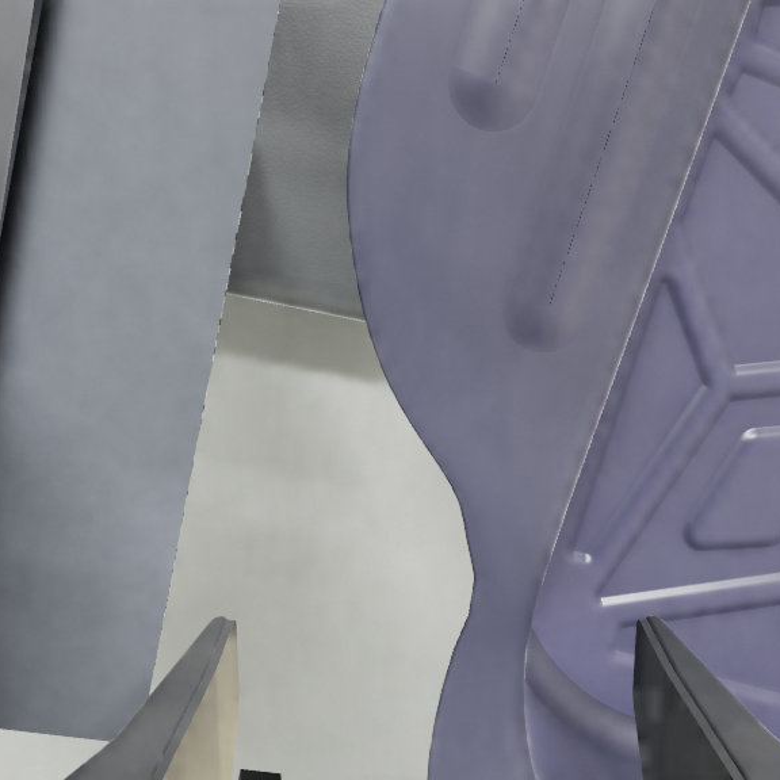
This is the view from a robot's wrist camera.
The depth of pixel (117, 711) is 180 millimeters.
The depth of pixel (156, 71) is 161 millimeters.
The arm's lateral step to align the jaws with pixel (117, 711) is 55 millimeters left.
